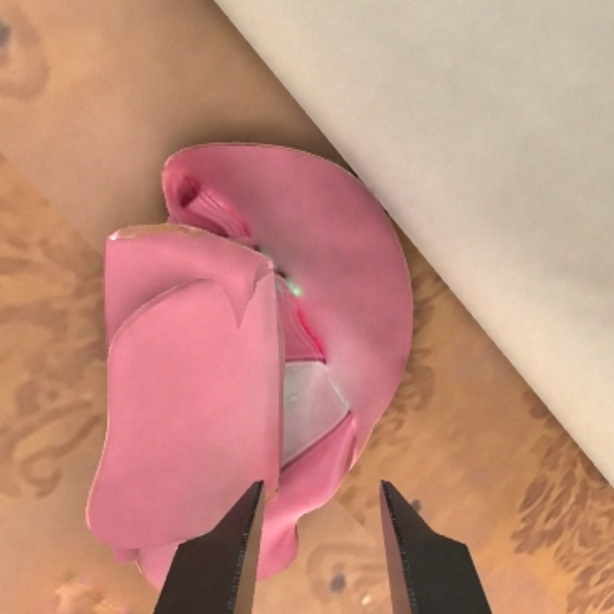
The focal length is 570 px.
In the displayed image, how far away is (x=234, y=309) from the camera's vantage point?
0.187 metres

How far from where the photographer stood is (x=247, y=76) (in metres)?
0.226

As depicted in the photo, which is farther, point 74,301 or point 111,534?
point 74,301

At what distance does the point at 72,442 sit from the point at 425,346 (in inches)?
6.51

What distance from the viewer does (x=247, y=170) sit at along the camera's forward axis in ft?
0.733

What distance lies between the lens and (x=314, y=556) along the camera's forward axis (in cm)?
31.3

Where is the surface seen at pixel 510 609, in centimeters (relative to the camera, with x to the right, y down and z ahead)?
(11.6, 16.5, 35.9)

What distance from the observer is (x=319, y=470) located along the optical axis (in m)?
0.245

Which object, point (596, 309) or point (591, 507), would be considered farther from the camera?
point (591, 507)

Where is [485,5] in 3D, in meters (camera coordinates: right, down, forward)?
(0.026, -0.044, 0.076)

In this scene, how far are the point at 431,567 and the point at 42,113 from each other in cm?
20.2

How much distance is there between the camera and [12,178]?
220 mm

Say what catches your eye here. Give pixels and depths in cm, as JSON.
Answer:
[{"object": "pink cloth", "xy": [235, 280], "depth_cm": 18.4}]

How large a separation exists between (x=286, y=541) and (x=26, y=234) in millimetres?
167

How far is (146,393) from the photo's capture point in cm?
19.5

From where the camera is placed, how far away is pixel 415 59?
109mm

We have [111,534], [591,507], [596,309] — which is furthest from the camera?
[591,507]

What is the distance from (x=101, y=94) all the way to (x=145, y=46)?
0.085 ft
